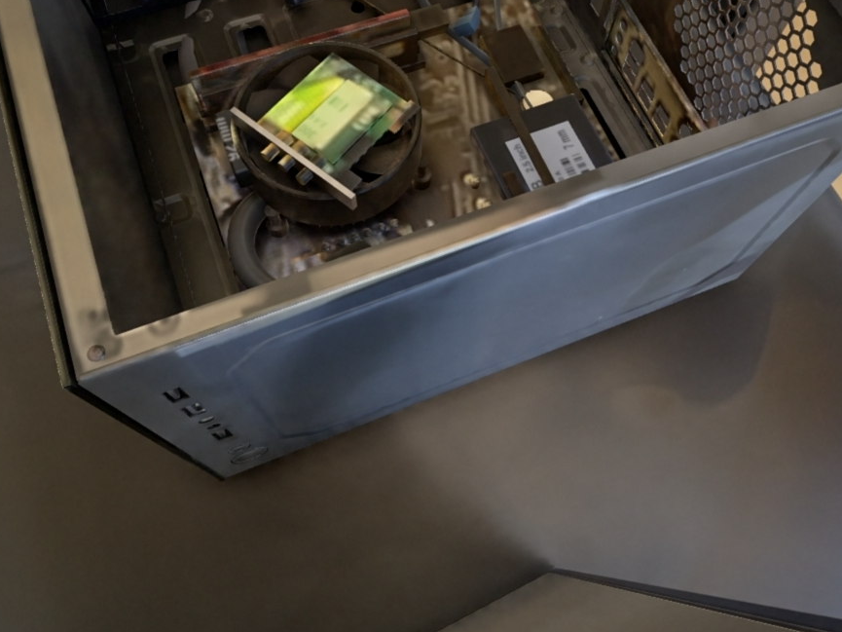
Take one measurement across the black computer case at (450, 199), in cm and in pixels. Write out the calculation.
Physical size: about 32.4 cm
Edge pixels: (21, 199), (815, 199)
Apparent size = 815 - 21 = 794 px
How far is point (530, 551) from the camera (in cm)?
39.1
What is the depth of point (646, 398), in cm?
42.1
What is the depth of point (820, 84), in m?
0.324
